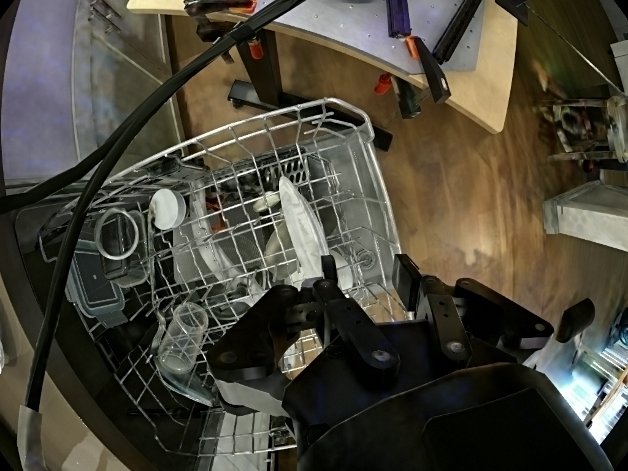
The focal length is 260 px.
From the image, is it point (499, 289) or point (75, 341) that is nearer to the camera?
point (75, 341)

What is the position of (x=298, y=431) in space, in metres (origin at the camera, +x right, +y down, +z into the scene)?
(-0.004, 0.050, 0.054)

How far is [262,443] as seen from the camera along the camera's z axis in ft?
2.16

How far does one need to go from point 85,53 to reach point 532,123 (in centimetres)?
191.5

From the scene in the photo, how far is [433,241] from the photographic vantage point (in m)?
1.13

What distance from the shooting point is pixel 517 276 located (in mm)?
1224

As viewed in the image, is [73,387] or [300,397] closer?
[300,397]

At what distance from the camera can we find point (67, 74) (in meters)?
0.26

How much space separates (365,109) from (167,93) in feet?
3.52

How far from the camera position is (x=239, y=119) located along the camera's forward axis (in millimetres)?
966

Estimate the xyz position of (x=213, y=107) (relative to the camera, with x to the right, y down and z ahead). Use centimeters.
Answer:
(-41.5, -53.2, 94.5)

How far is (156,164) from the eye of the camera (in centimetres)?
28.6

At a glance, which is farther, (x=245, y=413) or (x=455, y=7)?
(x=455, y=7)

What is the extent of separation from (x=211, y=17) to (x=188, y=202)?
1.551 ft

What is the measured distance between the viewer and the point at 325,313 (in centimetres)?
10.5

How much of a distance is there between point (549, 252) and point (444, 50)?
5.536 ft

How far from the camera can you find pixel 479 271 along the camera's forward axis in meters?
1.19

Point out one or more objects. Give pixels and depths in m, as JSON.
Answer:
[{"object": "white plate", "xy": [313, 245], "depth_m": 0.370}, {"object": "dishwasher rack", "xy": [121, 341], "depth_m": 0.395}, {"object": "clear glass", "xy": [178, 349], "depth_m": 0.334}]
